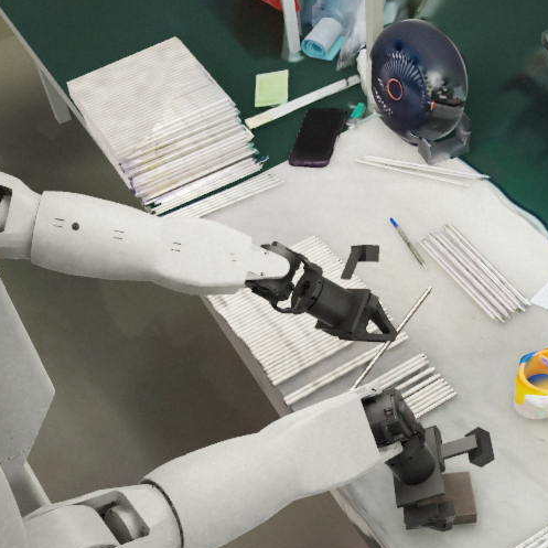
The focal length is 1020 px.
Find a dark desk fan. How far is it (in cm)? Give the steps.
Position in the image: (422, 68)
Opposite edges: (375, 39), (458, 122)
Span in the image = sqrt((458 - 375)**2 + (122 - 39)**2) = 117 px
Actual span ~ 21.6 cm
Depth = focal length * actual span / span in the image = 1020 * 21.6 / 117 = 188.3 cm
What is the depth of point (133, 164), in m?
1.83
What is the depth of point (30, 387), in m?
0.96
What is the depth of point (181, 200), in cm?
188.1
